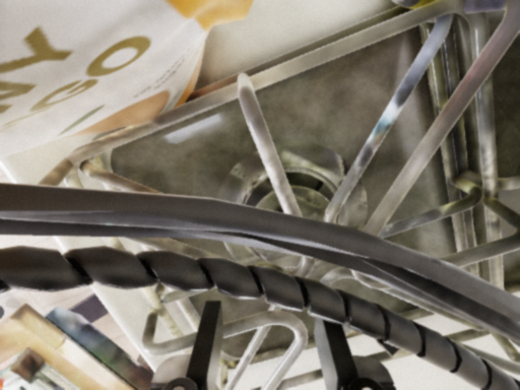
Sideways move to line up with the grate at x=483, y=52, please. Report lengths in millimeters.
That's 75 mm to the right.
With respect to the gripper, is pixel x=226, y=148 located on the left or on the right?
I'd say left.
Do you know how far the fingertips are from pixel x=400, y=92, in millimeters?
Around 122 mm, I'd say.
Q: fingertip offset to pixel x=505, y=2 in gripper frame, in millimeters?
Move 83 mm to the right, 128 mm up and 15 mm forward.
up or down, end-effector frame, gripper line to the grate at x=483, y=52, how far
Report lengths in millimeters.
Move 111 mm up.
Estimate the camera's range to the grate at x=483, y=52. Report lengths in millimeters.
100 mm.
